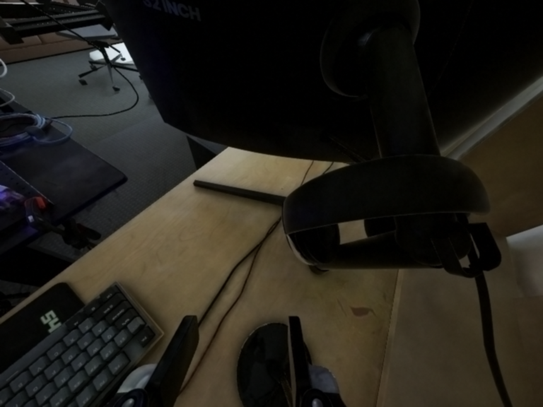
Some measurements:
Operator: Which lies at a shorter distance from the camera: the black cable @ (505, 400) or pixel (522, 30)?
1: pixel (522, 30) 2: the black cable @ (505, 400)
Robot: 2
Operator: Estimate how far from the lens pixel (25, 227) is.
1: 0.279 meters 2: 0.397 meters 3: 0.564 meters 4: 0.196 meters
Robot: 2
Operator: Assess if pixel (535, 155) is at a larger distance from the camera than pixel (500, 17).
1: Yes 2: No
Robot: 1
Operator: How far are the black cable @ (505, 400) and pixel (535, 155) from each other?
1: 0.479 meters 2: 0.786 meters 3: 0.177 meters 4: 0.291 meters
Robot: 1
